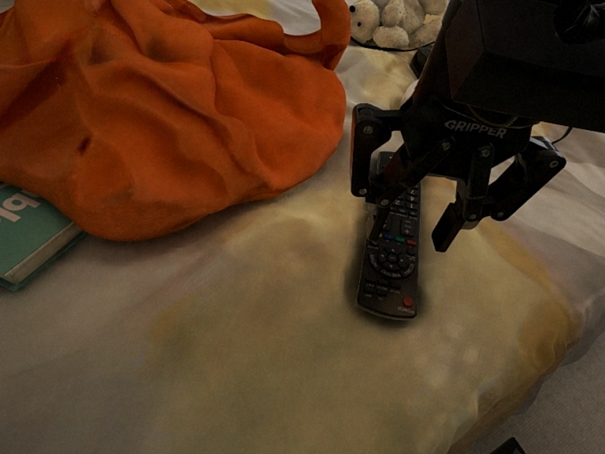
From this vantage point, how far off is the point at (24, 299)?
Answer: approximately 25.9 centimetres
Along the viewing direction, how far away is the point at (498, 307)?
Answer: approximately 31.8 centimetres
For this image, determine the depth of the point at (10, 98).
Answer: approximately 27.1 centimetres
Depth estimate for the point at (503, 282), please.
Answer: approximately 33.0 centimetres
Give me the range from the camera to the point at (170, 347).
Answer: approximately 24.0 centimetres
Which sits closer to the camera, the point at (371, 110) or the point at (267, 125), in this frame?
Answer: the point at (371, 110)
